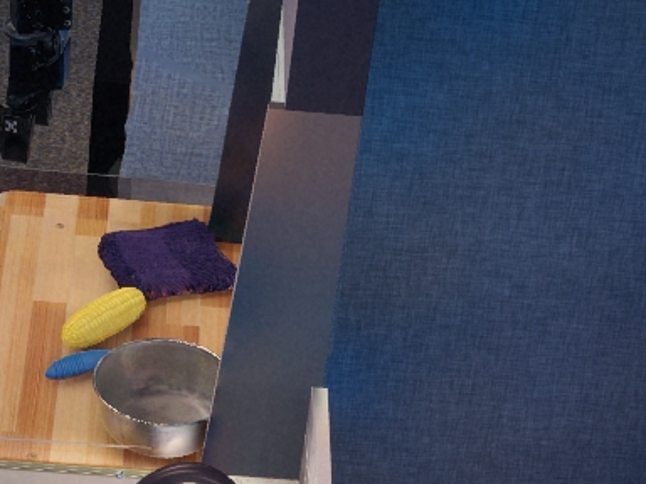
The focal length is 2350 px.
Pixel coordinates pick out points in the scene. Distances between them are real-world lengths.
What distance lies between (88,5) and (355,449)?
1352 mm

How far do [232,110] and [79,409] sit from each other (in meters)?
0.319

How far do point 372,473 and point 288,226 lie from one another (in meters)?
0.723

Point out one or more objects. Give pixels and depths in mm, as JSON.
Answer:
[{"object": "purple towel", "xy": [187, 268], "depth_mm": 2095}, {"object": "blue handled metal spoon", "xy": [79, 360], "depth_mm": 1973}, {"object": "yellow corn cob", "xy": [91, 320], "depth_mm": 1999}]

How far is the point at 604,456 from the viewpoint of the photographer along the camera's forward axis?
8.000 ft

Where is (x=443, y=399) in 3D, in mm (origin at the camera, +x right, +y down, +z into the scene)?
(122, 160, 2389)

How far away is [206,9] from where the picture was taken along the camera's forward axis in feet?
7.049

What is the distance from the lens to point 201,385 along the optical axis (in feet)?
6.449

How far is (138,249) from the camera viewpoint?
2114 millimetres

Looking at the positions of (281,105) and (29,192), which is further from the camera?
(29,192)

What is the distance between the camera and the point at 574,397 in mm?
2398

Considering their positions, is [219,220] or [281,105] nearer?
[281,105]

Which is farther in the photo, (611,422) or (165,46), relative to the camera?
(611,422)

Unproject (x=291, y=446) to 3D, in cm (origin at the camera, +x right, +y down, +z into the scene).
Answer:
(-2.5, 16.4, 188.2)

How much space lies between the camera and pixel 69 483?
1.898m

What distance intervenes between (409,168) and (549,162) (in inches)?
5.29

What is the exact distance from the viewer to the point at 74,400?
1.953 meters

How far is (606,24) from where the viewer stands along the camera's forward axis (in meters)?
2.180
